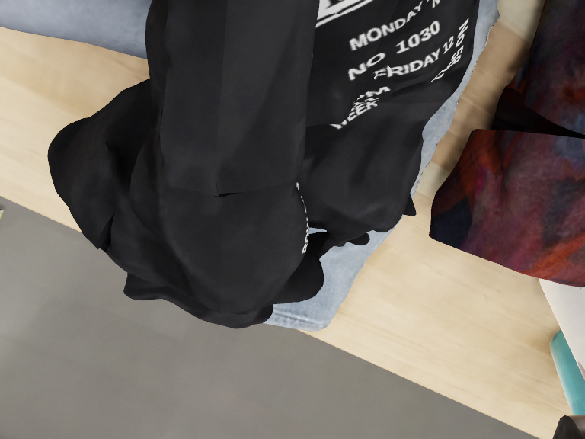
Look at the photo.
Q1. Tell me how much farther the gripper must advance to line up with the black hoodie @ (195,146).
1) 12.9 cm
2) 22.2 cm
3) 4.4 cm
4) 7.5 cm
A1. 1

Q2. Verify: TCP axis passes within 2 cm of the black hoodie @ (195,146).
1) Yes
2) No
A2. 2

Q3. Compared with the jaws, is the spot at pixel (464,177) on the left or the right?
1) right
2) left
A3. 1

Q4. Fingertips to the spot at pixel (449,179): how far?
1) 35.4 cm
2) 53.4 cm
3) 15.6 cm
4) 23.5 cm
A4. 1

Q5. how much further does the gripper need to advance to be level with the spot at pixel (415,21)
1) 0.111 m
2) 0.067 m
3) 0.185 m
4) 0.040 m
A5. 3

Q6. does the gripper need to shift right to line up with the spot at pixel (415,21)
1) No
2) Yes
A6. 2

